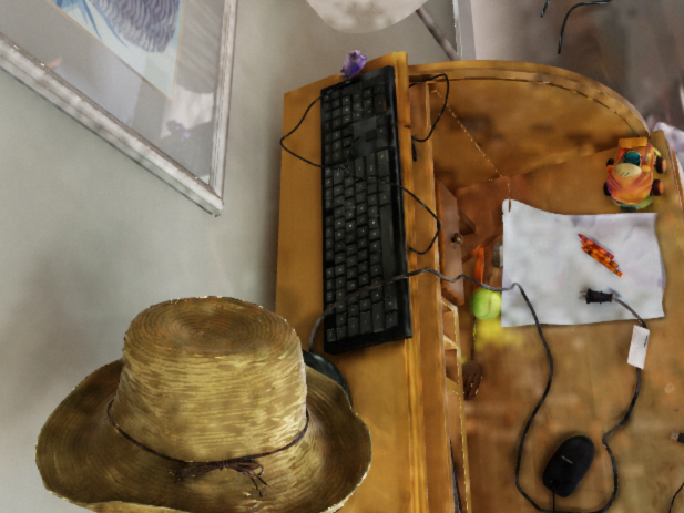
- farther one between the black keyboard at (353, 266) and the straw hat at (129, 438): black keyboard
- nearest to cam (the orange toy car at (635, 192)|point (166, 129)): point (166, 129)
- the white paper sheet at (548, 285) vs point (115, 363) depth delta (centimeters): 59.8
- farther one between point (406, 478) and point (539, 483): point (539, 483)
